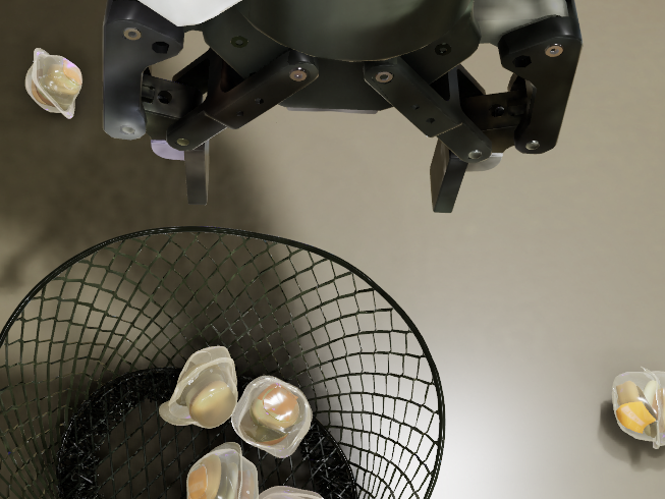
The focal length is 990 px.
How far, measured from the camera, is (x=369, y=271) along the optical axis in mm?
589

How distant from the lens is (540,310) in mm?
586

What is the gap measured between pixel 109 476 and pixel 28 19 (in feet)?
1.081

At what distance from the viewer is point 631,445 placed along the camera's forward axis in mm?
549

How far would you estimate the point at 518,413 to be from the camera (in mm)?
551

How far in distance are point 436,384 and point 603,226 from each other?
23.2 cm

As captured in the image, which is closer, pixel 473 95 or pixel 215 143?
pixel 473 95

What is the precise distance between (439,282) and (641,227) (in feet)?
0.449

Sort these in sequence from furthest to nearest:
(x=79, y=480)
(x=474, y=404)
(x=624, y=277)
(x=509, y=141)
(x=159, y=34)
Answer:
(x=624, y=277), (x=474, y=404), (x=79, y=480), (x=509, y=141), (x=159, y=34)

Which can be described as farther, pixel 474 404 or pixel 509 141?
pixel 474 404

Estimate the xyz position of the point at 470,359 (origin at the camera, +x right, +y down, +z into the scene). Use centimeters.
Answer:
(7.8, 6.2, 56.5)

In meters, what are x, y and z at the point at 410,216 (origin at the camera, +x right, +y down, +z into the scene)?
(0.048, -0.020, 0.612)

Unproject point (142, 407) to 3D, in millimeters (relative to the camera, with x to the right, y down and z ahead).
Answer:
(-103, 86, 531)

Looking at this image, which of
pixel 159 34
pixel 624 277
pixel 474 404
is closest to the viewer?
pixel 159 34

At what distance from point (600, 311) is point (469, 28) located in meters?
0.337

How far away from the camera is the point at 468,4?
282 millimetres

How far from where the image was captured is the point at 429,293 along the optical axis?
0.585m

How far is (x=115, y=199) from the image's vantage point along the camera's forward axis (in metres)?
0.597

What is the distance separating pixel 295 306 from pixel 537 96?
28.4 cm

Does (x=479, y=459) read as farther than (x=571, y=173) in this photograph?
No

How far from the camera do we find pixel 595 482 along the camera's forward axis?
53.6cm

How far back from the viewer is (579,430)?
1.805 ft

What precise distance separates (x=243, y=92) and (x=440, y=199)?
0.098 m
